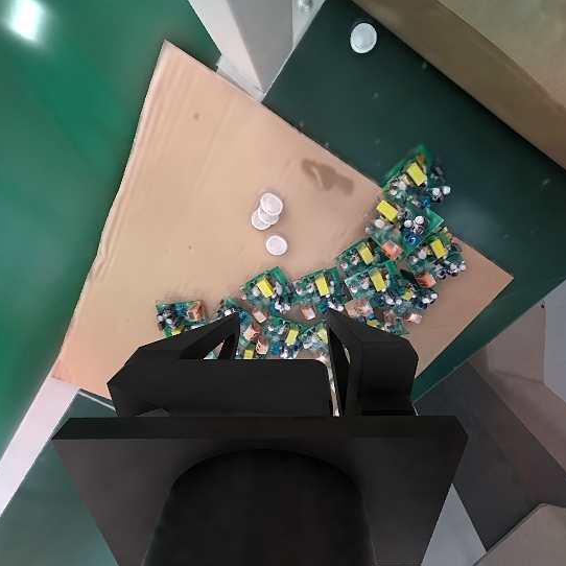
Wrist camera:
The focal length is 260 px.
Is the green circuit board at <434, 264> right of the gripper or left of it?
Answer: Right
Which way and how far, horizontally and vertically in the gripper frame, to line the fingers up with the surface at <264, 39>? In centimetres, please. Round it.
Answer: Left 1 cm / up 16 cm
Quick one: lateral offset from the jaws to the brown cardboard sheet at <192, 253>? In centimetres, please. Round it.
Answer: Left 9 cm
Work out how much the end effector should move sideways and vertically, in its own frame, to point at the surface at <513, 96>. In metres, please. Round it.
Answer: Right 0.15 m / up 0.14 m
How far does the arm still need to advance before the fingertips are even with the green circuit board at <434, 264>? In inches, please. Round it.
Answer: 3 in
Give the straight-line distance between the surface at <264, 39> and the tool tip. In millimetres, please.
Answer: 160 mm
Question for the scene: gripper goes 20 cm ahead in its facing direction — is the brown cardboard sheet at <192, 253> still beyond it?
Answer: Nope
